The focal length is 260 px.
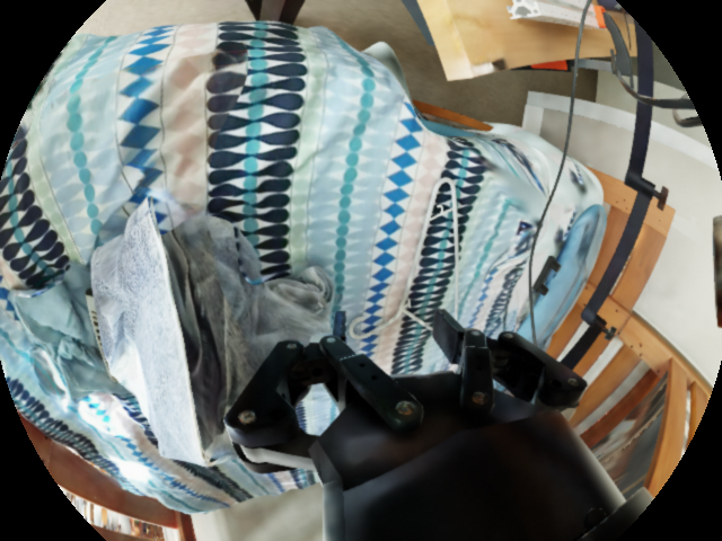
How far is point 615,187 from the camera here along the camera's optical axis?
70.6 cm

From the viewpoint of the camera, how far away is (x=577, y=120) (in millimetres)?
838

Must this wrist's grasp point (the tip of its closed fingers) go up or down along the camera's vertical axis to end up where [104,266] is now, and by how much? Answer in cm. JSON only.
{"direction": "up", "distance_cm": 3.8}

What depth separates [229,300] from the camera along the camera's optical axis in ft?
0.841

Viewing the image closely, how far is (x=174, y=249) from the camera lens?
0.648 ft

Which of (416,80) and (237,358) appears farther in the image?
(416,80)

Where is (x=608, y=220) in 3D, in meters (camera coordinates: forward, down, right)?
(0.785, -0.235, 1.162)

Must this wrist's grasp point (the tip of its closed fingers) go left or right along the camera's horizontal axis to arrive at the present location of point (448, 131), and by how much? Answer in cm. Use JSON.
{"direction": "right", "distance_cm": 13.8}

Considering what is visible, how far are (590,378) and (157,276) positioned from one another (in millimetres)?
1764

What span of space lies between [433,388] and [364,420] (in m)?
0.030

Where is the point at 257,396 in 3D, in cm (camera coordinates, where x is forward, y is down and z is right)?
(7.6, 4.3, -3.5)

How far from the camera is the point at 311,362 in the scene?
11.1 centimetres

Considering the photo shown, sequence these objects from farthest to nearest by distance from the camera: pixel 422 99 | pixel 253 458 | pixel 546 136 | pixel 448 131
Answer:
pixel 546 136 → pixel 422 99 → pixel 448 131 → pixel 253 458

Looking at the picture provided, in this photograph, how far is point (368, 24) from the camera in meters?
0.621

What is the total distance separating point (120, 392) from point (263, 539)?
124.3cm

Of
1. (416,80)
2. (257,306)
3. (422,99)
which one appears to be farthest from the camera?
(422,99)

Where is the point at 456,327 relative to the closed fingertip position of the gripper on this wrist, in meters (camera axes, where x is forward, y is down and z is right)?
(-0.035, -0.002, 0.035)

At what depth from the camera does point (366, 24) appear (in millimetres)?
619

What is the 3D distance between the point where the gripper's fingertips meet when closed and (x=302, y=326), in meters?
0.159

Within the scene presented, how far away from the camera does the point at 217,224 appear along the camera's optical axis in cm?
24.0

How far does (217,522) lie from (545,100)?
2.946 metres

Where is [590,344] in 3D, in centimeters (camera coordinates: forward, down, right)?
(27.1, 11.4, 35.4)

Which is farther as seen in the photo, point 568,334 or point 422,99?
point 568,334

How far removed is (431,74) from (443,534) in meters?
1.199

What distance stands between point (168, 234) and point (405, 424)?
0.822ft

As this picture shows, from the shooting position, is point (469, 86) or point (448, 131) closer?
point (448, 131)

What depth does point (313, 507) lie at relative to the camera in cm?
94.2
